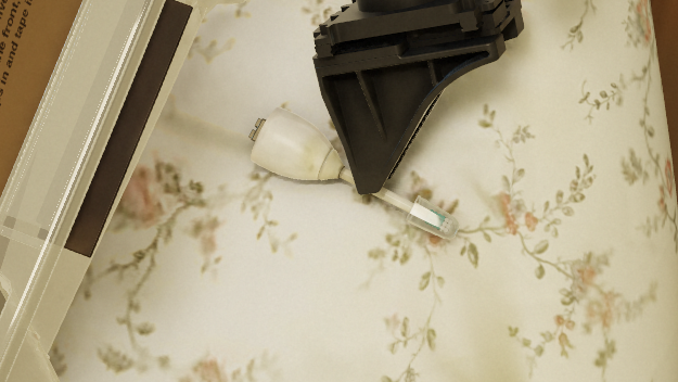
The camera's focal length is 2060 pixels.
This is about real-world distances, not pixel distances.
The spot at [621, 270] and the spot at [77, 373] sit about 32 centimeters from each other.
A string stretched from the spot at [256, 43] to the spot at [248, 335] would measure 17 centimeters.
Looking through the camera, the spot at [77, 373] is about 116 centimeters away.
